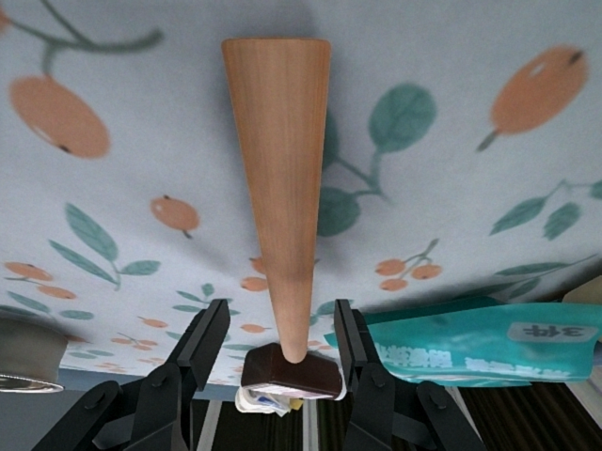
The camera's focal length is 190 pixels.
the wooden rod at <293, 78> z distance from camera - 4.0 cm
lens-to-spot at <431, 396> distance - 6.5 cm
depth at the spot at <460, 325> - 13.0 cm
